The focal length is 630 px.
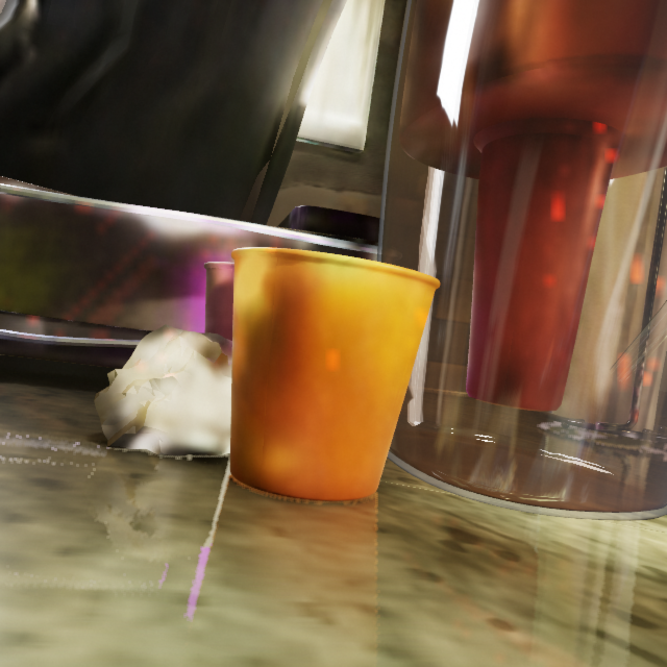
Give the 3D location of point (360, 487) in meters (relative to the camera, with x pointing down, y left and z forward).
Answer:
(0.055, -0.009, 0.224)

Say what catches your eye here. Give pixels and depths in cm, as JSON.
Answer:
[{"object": "crumpled white napkin", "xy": [179, 412], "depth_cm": 25.2}, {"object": "orange cup", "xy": [300, 424], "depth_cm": 21.2}]

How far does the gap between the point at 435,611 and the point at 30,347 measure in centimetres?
30.2

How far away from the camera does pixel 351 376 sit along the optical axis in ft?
0.69

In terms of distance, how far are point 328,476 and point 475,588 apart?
6.9 cm

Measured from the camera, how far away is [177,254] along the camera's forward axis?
0.38 meters

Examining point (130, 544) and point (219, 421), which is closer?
point (130, 544)

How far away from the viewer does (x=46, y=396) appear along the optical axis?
34.6cm

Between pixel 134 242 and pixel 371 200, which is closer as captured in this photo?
pixel 134 242

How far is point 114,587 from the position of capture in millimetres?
133

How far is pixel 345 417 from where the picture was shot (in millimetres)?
213

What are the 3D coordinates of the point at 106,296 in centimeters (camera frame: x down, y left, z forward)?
(-2.2, 13.3, 37.1)

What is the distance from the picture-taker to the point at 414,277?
0.22 m

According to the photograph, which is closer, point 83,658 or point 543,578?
point 83,658

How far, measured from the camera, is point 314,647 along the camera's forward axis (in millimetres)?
120

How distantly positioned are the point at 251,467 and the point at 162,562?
0.238 ft

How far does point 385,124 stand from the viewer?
2.366 feet

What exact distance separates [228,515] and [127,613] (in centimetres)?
6.8
